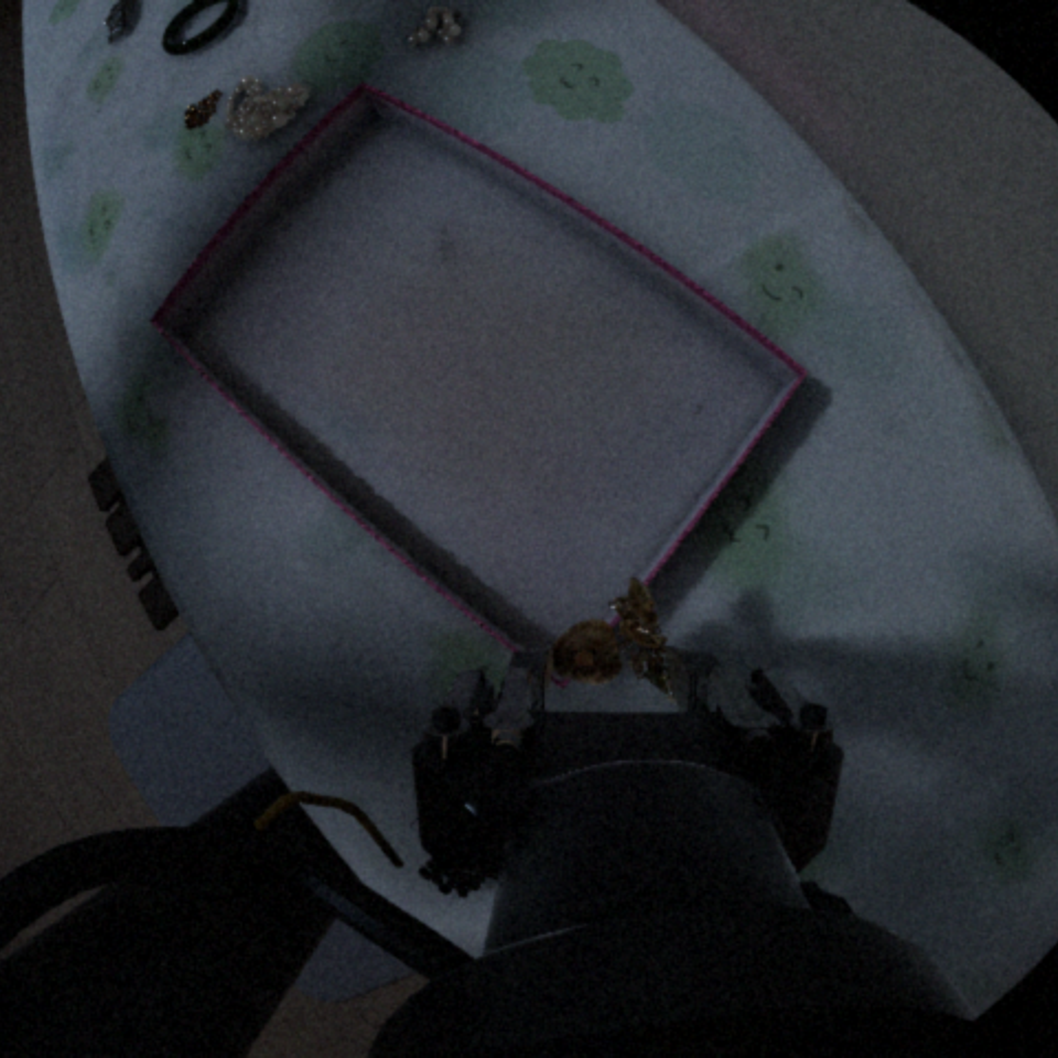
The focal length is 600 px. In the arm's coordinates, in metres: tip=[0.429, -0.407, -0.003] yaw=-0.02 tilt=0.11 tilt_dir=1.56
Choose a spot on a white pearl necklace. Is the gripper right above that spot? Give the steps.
White pearl necklace: pixel (267, 115)
Going straight down, the gripper lands at: (606, 636)
Error right in the picture ≈ -0.222 m
Error up in the picture ≈ 0.323 m
Picture right, in the arm's axes = (cos(yaw), sin(yaw)) = (cos(-0.02), sin(-0.02)) = (1.000, -0.020)
Picture up, in the arm's axes = (-sin(yaw), cos(yaw)) = (0.020, 1.000)
Move = error right × picture right + error up × picture up = -0.222 × (1.000, -0.020) + 0.323 × (0.020, 1.000) = (-0.216, 0.327) m
Goal = tip + move = (0.429, -0.407) + (-0.216, 0.327) = (0.213, -0.080) m
Length of the move = √((-0.216)² + 0.327²) = 0.392 m
Lined up (within 0.02 m)? 0.392 ≥ 0.02, so no
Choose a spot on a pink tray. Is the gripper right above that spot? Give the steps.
Pink tray: pixel (486, 437)
Going straight down, the gripper lands at: (606, 636)
Error right in the picture ≈ -0.060 m
Error up in the picture ≈ 0.096 m
Picture right, in the arm's axes = (cos(yaw), sin(yaw)) = (cos(-0.02), sin(-0.02)) = (1.000, -0.020)
Picture up, in the arm's axes = (-sin(yaw), cos(yaw)) = (0.020, 1.000)
Move = error right × picture right + error up × picture up = -0.060 × (1.000, -0.020) + 0.096 × (0.020, 1.000) = (-0.058, 0.097) m
Goal = tip + move = (0.429, -0.407) + (-0.058, 0.097) = (0.371, -0.310) m
Length of the move = √((-0.058)² + 0.097²) = 0.113 m
Lined up (within 0.02 m)? 0.113 ≥ 0.02, so no
